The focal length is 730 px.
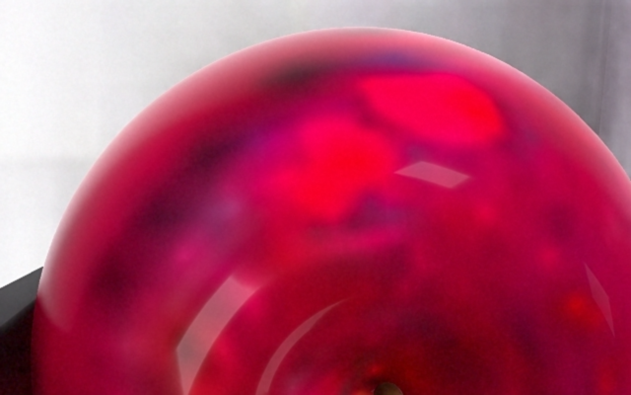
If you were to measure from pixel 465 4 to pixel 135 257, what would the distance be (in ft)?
0.44

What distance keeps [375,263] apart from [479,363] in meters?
0.02

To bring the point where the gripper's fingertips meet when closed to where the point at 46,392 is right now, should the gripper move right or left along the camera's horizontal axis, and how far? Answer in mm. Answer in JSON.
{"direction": "left", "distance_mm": 30}

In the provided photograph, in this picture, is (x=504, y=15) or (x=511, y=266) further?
(x=504, y=15)

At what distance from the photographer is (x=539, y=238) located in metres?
0.07

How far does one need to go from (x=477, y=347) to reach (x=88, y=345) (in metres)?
0.04

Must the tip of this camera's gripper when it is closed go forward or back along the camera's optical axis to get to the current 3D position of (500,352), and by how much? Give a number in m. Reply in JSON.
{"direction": "back", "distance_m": 0.038}

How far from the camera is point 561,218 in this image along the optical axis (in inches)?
2.80

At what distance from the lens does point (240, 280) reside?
67 millimetres

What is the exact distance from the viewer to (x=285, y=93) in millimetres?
73

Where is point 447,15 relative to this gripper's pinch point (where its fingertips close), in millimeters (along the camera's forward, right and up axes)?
(69, 31, 59)

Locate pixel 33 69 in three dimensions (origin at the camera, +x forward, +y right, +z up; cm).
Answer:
(16.9, -6.6, 3.0)

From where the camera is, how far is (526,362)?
2.81 inches

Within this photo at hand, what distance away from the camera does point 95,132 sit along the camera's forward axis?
0.17 meters

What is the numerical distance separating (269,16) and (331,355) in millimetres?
118

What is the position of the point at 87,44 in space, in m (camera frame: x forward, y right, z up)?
(0.170, -0.053, 0.036)

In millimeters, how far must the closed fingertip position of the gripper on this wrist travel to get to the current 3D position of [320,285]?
43

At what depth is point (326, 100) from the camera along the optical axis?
72mm

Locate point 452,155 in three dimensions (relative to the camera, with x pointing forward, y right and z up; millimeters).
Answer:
(70, 13, 4)

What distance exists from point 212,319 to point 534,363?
32 mm

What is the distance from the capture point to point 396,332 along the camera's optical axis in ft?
0.24

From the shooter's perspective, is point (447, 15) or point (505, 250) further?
point (447, 15)

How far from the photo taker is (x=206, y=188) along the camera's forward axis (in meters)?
0.07
